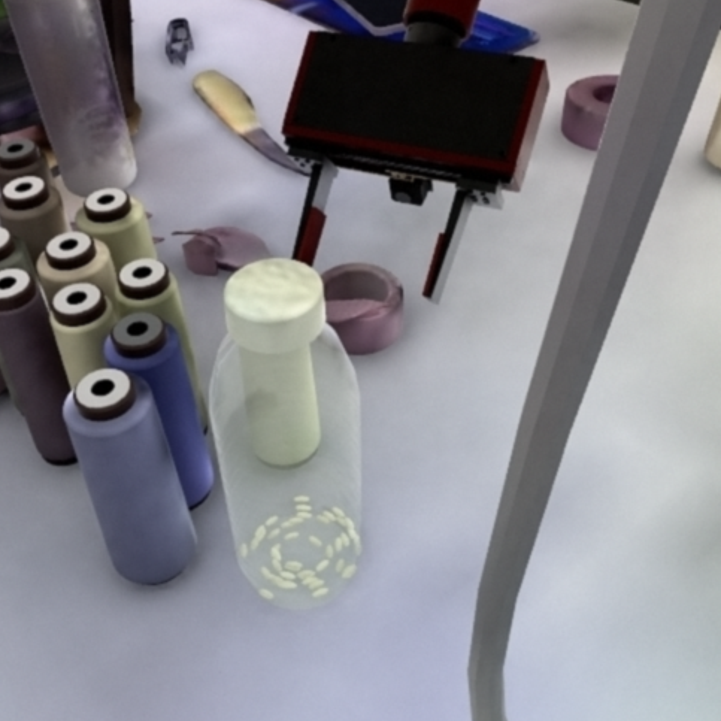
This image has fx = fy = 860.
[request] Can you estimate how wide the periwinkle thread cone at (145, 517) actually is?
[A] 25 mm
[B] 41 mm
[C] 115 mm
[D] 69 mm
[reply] B
